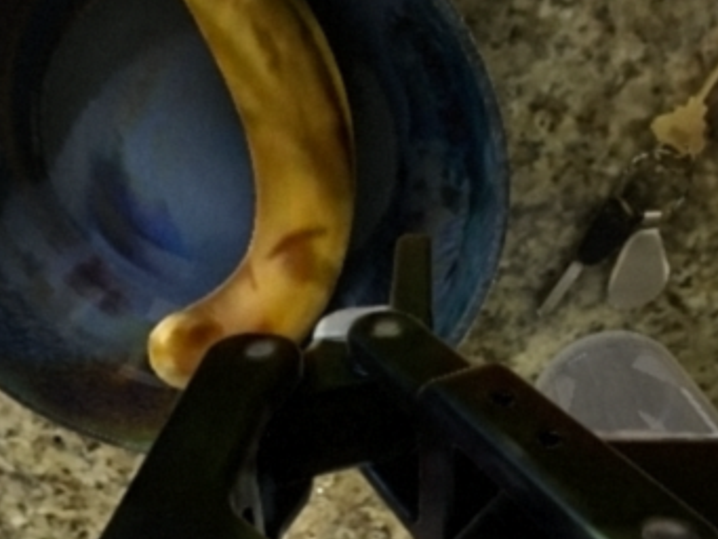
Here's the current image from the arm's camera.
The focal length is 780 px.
Is the camera closer to pixel (321, 127) than to pixel (356, 289)? Yes
How far is the ripe banana at pixel (297, 133) away from pixel (455, 358)? (Unit: cm) Just the number. 15.4
Is it the ripe banana at pixel (297, 133) or pixel (455, 358) that's closer to the camera? pixel (455, 358)
What is the depth value of pixel (264, 17)? (Unit: cm) Just the number. 23.3
Pixel (264, 17) from pixel (32, 228), distance? (Unit: cm) Just the number. 11.8
What's the range from the camera to pixel (154, 93)? (Unit: cm) Just the number. 28.2
What's the depth to pixel (32, 228)? (Unit: cm) Just the number. 28.8
If I'm looking through this camera, how far away is pixel (628, 506)? (Unit: cm) Just the number. 7.4
